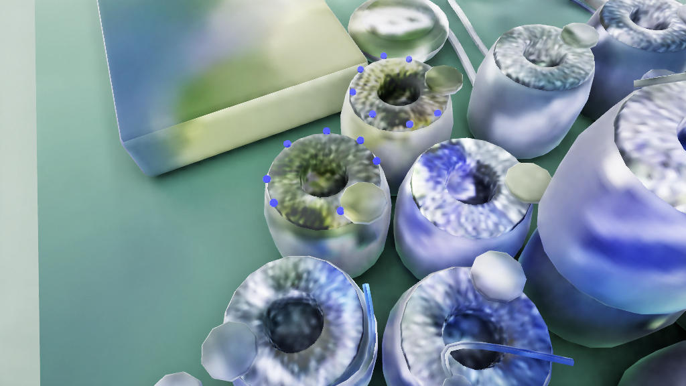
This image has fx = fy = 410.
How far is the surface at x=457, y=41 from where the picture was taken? 0.256 metres
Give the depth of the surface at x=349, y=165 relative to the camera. 0.154 metres
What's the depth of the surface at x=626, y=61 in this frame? 0.191 metres
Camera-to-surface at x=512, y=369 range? 0.113 metres
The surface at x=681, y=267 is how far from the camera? 0.091 metres
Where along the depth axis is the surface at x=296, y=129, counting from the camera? 0.229 metres
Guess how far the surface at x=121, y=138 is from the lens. 0.190 metres
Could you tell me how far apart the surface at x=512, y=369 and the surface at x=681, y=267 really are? 0.048 metres
